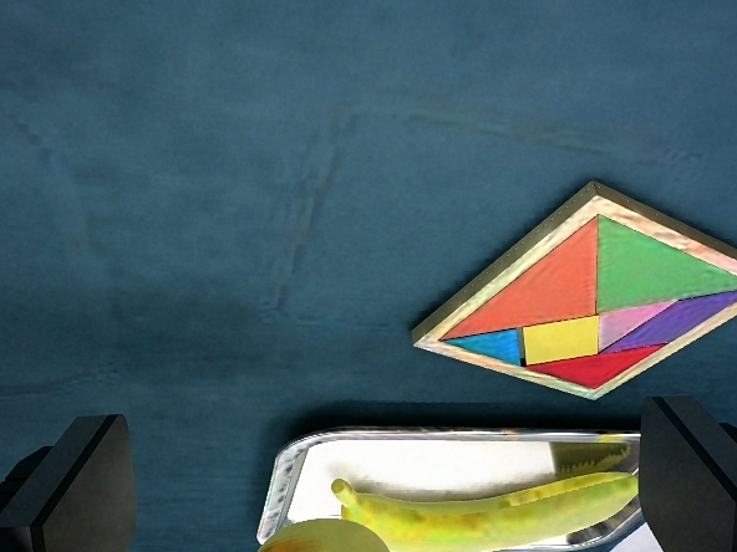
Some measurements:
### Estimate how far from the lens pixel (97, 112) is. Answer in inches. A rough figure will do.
Roughly 11 inches

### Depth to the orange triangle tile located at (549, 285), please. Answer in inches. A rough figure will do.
Roughly 15 inches

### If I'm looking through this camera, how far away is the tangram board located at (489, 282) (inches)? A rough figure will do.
Roughly 14 inches

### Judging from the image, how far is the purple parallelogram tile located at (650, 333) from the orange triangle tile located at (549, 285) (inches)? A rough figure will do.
Roughly 3 inches

